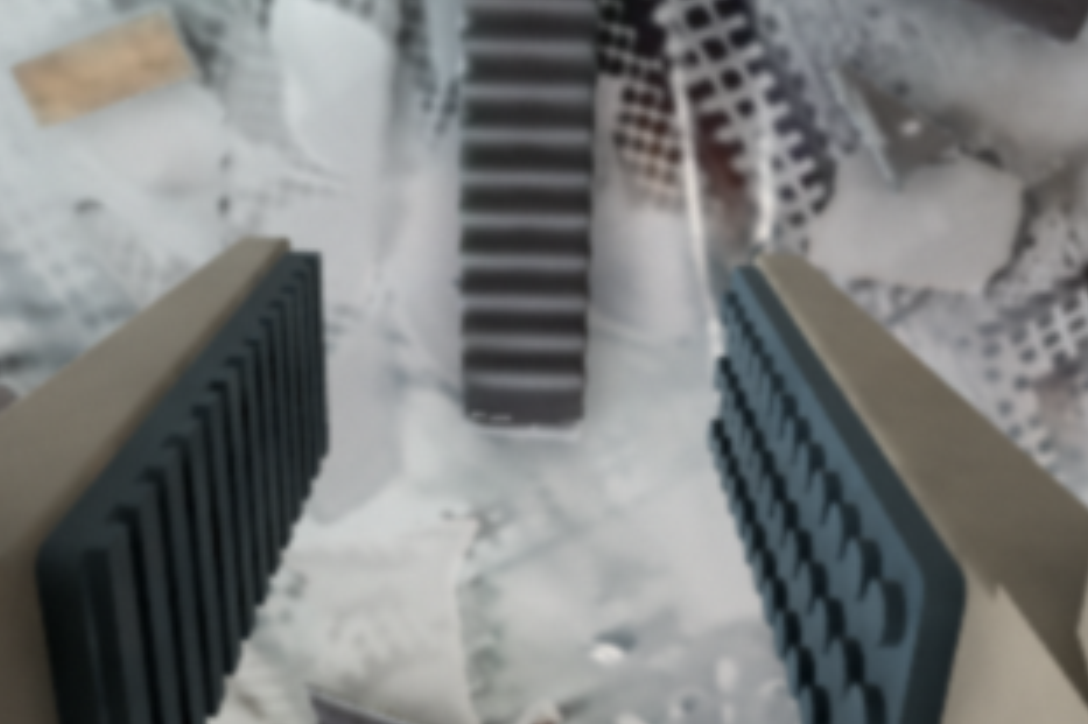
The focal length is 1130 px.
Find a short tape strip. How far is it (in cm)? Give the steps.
Location: (78, 71)
Edge pixels: (25, 98), (178, 41)
Size in pixels = √((178 − 25)² + (98 − 41)²) = 163 px
Physical size ≈ 2.9 cm
Depth = focal length × physical size ÷ size in pixels = 1130 × 2.9 ÷ 163 = 20.1 cm
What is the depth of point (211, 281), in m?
0.086
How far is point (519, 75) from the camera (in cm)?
19.1
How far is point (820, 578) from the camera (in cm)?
6.6
